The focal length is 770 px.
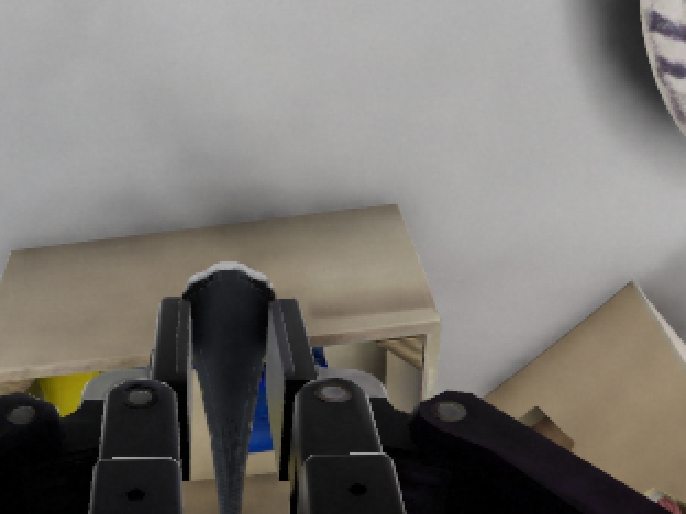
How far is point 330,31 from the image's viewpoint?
21.9cm

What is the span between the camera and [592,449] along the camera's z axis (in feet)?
0.865

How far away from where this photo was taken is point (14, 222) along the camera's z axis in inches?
9.38

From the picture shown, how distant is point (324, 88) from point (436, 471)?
0.141 metres

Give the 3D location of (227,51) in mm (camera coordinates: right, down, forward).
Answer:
(-32, -60, 217)

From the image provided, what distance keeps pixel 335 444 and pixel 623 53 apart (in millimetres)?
182

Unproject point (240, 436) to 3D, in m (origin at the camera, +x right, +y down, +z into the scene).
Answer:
(-0.025, 0.045, 0.188)

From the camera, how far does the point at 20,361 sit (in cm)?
19.8

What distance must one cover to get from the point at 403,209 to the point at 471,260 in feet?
0.116

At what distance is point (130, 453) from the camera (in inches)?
4.07

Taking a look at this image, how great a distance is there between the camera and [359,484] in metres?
0.096

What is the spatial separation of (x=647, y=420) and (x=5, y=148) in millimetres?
232

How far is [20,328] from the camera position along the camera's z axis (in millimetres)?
209

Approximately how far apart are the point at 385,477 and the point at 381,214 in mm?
159

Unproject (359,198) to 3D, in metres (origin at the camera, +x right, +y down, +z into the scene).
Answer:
(0.006, -0.019, 0.254)

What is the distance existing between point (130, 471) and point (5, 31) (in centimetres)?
15.8

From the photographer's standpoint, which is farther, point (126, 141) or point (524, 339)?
point (524, 339)

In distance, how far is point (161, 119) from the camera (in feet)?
0.742

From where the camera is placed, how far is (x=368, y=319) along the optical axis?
0.208 m
